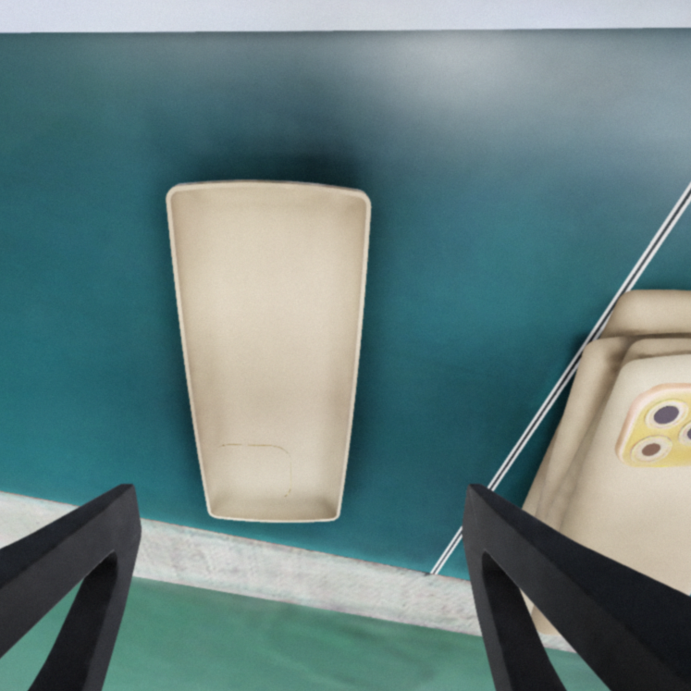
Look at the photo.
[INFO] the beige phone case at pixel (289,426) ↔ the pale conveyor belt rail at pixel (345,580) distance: 101 mm
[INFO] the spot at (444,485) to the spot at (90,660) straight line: 156 mm
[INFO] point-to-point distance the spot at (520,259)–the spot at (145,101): 114 mm
